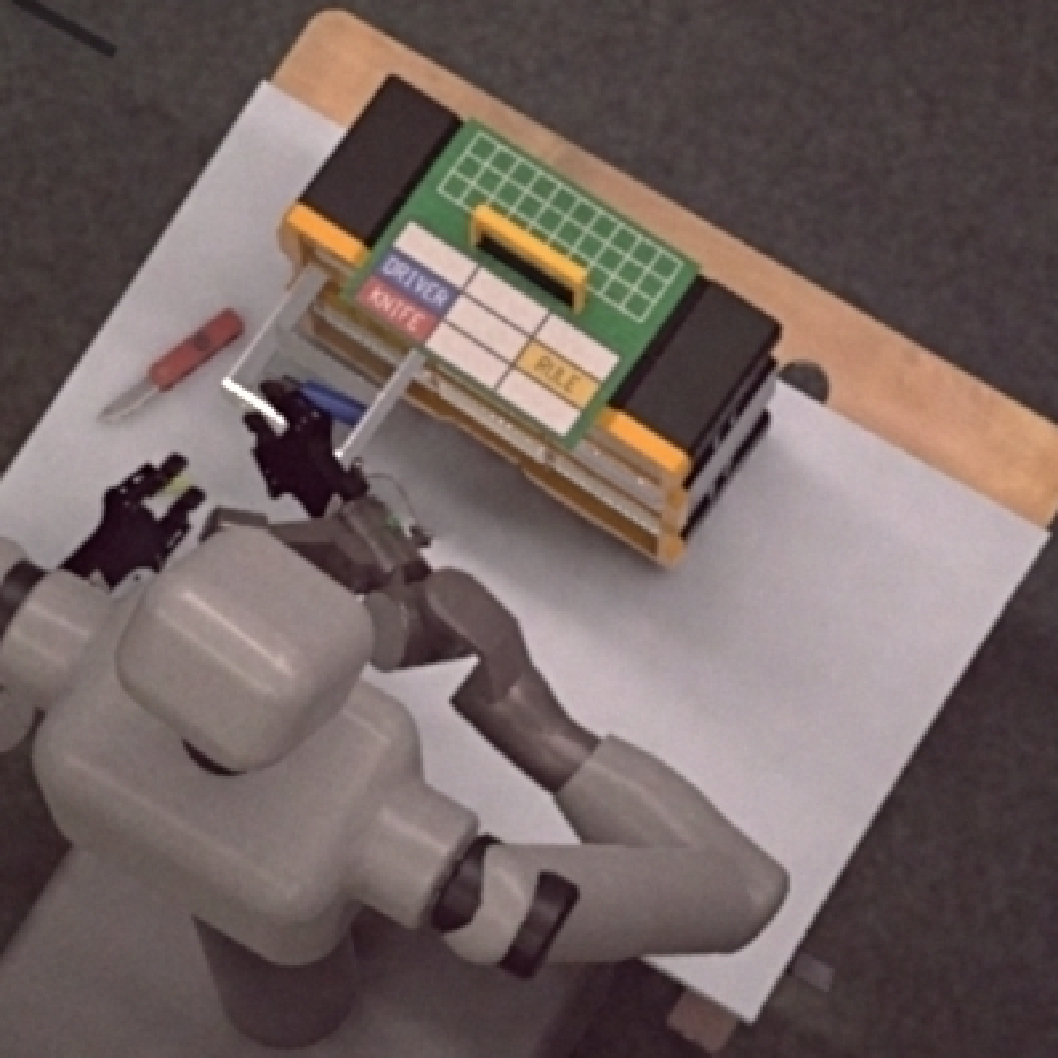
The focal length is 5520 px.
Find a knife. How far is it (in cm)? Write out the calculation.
Position in the image: (166, 368)
Edge pixels: (105, 419), (238, 317)
Apparent size = √((238 - 105)² + (419 - 317)²) = 168 px
Actual size ≈ 14.7 cm
Distance from the camera = focal length · actual size / apparent size = 5520 · 14.7 / 168 = 483.0 cm
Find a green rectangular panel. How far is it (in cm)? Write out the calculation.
Position in the image: (437, 299)
Edge pixels: (404, 206), (636, 358)
Apparent size = √((636 - 404)² + (358 - 206)²) = 277 px
Actual size ≈ 23.0 cm
Distance from the camera = focal length · actual size / apparent size = 5520 · 23.0 / 277 = 458.3 cm
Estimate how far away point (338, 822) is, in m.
4.10
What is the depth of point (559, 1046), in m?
5.09
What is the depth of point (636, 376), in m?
4.50
